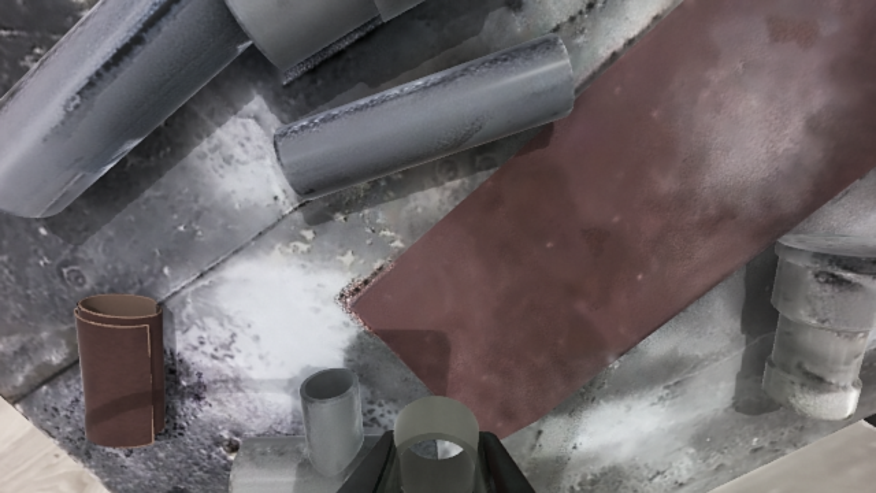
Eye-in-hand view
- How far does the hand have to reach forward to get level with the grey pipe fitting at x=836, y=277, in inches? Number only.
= 2.0
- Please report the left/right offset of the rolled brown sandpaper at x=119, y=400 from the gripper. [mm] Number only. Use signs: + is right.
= -131
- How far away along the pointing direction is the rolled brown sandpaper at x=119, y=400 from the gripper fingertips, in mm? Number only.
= 55
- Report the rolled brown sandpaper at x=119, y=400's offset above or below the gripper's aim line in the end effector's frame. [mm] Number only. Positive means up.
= -28
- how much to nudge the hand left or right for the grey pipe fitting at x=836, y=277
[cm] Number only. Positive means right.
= +13.9
